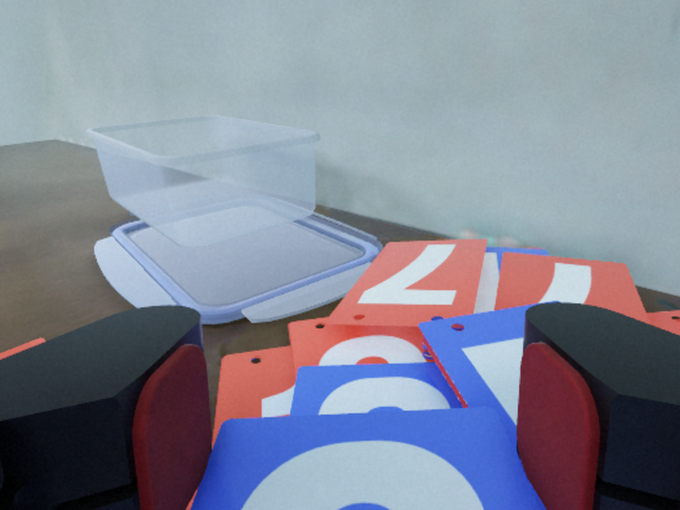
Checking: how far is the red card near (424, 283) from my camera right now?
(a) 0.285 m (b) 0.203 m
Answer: (a)
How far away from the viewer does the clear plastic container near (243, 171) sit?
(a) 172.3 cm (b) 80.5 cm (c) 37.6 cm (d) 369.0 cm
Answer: (c)
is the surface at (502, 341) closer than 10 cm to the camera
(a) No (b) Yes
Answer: (a)
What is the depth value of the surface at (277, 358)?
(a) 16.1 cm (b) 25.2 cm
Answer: (b)
